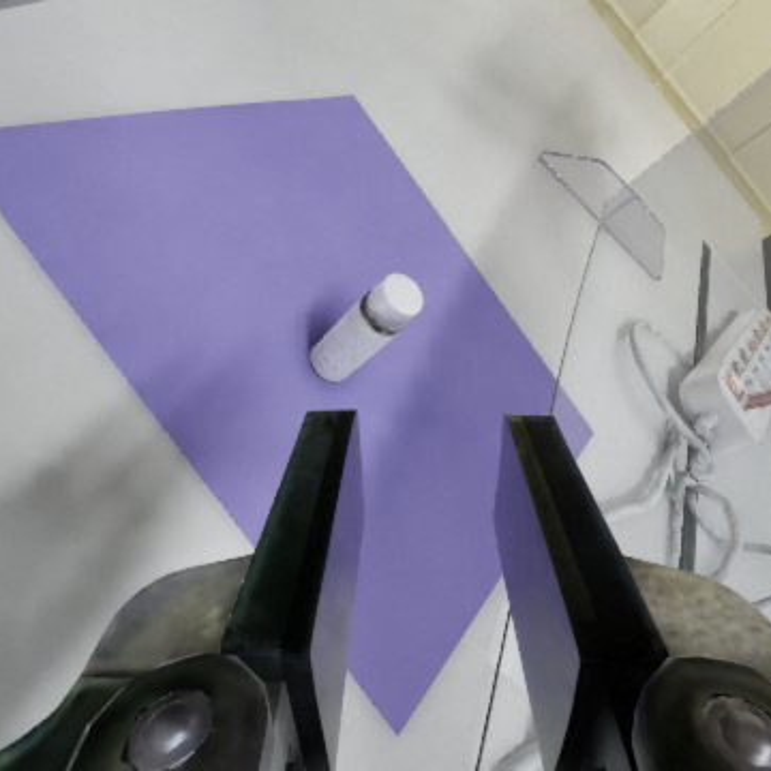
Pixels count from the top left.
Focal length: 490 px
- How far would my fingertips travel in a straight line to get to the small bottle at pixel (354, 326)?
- About 160 mm
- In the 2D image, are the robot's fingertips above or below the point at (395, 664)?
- Above
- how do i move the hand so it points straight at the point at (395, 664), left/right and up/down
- Left: 10 mm, down: 180 mm
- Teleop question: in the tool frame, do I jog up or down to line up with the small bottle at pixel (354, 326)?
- Down
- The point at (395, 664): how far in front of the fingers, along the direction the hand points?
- About 82 mm
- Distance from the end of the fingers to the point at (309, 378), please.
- About 198 mm
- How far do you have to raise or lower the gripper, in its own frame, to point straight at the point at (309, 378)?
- Down: 75 mm
